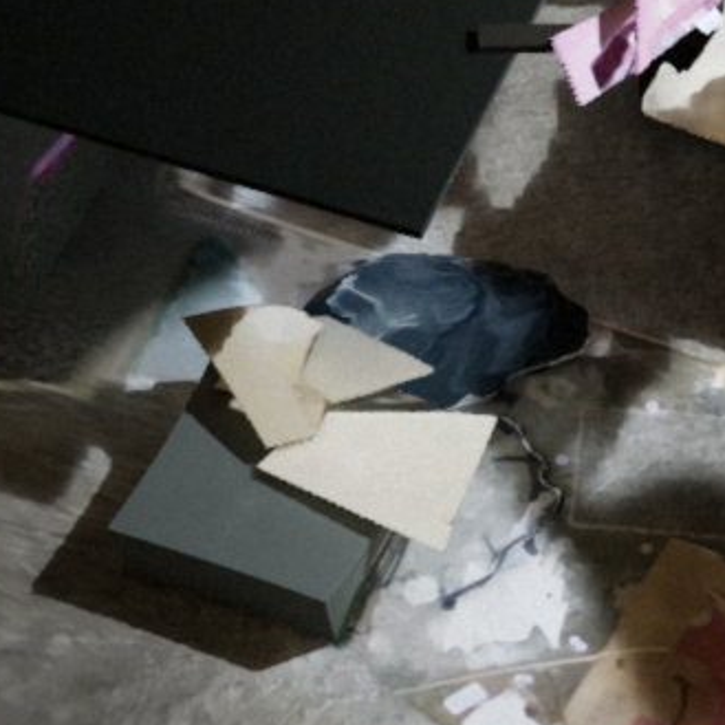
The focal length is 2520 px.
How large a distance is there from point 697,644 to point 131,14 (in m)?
1.404

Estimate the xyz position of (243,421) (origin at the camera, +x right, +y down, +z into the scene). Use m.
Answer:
(-0.205, 0.102, 4.338)

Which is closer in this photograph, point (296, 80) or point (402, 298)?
point (296, 80)

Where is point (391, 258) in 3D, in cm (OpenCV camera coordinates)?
(5.2, -18.8, 457.3)

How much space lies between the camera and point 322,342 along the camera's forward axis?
14.308ft

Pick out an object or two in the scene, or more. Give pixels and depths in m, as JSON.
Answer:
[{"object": "box", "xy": [254, 492], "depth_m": 4.258}]

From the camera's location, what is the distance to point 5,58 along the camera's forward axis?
4173 mm

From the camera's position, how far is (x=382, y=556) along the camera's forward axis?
4262 millimetres

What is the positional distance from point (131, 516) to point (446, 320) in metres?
0.665

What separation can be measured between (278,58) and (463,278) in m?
0.608

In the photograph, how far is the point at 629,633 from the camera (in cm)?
420.1

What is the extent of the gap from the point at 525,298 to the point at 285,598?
70.5cm

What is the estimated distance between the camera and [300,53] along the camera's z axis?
4108mm

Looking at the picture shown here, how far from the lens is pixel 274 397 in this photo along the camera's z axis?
428.0 centimetres

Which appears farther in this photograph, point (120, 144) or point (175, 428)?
point (175, 428)

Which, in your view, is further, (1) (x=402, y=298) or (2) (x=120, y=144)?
(1) (x=402, y=298)

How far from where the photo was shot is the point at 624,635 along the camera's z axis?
420.0 cm

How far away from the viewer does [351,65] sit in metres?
4.083
